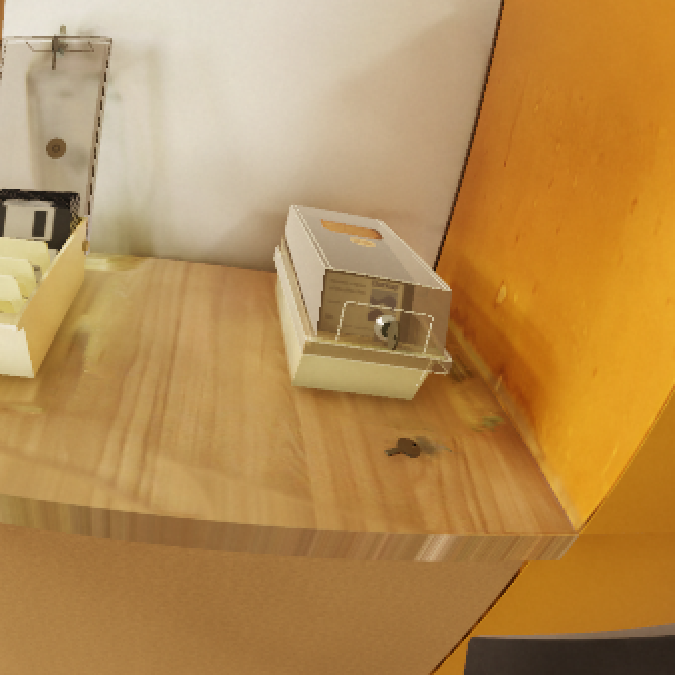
Prompt: If you measured from the camera, would the surface at (418, 645) or the closed disk box at (336, 326) be closer?
Response: the closed disk box at (336, 326)

Prompt: Is it the surface at (234, 577) or the surface at (565, 597) that's farther from the camera?
Response: the surface at (565, 597)

Prompt: What is the depth value of the surface at (382, 394)? I need it in centimetres.
Response: 47.7 centimetres

